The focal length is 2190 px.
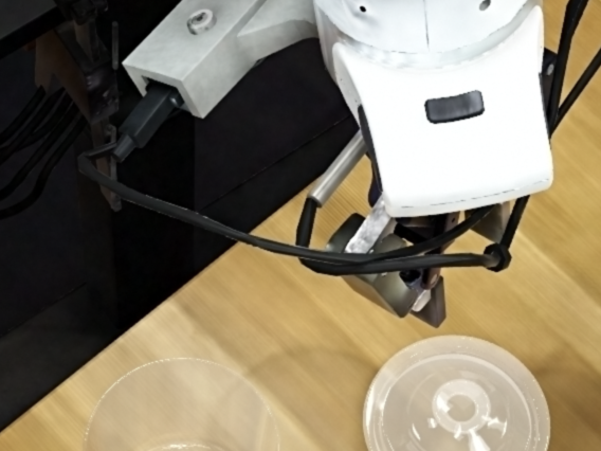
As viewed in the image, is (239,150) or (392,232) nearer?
(392,232)

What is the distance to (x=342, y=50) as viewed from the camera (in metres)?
0.817

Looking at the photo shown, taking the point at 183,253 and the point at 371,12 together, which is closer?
the point at 371,12

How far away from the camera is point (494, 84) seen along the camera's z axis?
0.807m

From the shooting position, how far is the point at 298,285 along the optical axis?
1.122 metres

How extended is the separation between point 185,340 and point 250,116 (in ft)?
3.017

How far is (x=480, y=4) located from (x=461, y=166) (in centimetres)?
5.9

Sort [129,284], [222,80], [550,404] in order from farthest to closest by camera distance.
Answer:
[129,284], [550,404], [222,80]

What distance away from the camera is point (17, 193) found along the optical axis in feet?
6.449

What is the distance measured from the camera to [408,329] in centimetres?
111.4

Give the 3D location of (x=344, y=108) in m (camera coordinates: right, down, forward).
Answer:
(0.041, -0.108, 2.020)

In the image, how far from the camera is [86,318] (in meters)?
1.837

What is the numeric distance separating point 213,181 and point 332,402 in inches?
35.45

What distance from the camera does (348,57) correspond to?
32.06 inches

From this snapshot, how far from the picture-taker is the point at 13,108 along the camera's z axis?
78.90 inches

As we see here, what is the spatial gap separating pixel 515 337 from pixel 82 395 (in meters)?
0.222

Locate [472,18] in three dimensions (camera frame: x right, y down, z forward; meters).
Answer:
(0.062, -0.075, 0.791)
